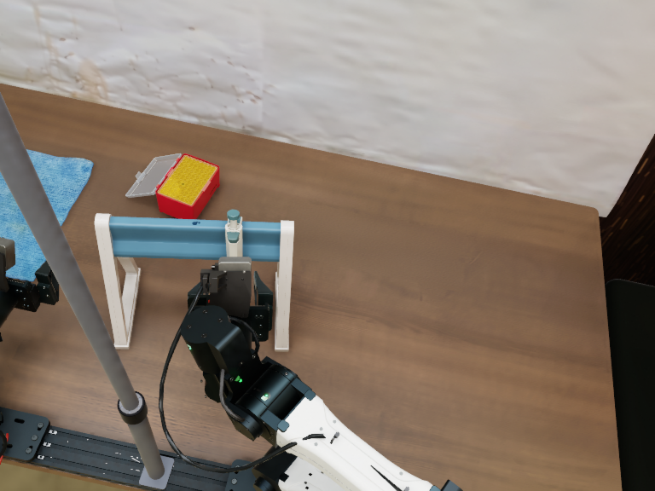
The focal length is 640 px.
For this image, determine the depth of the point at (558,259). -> It's 136 cm away.
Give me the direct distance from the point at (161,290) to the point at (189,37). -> Roughly 52 cm in a straight line.
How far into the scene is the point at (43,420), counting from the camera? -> It's 102 cm away.
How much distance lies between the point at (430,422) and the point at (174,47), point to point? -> Around 90 cm.
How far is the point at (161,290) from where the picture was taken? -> I'd estimate 122 cm.
